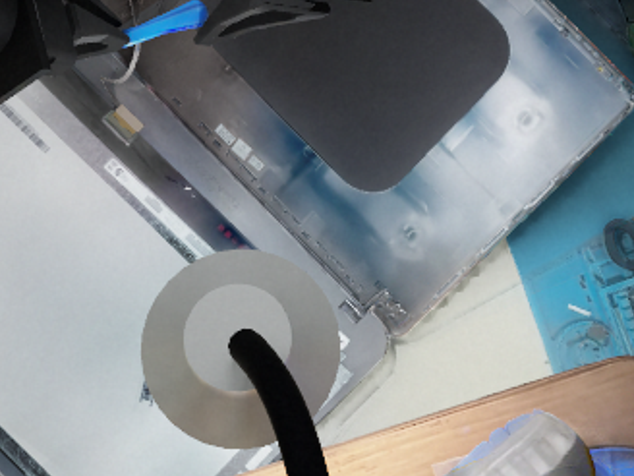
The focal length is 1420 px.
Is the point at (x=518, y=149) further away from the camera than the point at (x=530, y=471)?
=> Yes
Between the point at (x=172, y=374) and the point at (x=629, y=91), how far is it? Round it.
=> Roughly 19 inches
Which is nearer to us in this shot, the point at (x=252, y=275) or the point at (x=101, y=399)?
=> The point at (x=252, y=275)
